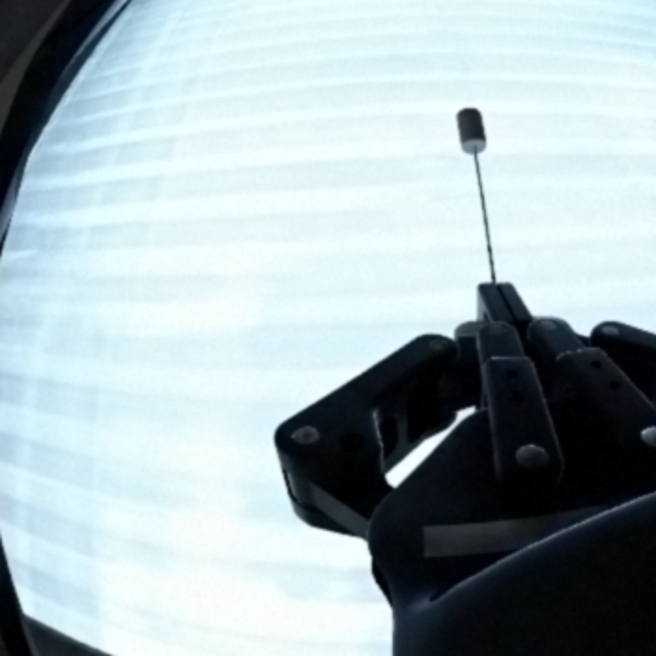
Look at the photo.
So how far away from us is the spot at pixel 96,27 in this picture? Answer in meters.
0.031 meters

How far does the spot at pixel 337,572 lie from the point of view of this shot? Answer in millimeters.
168 millimeters

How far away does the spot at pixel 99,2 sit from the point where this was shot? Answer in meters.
0.028 meters

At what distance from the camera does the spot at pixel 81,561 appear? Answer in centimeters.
18.4 centimeters

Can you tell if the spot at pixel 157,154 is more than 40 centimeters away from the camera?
no

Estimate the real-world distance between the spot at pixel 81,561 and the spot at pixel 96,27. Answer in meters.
0.241 meters

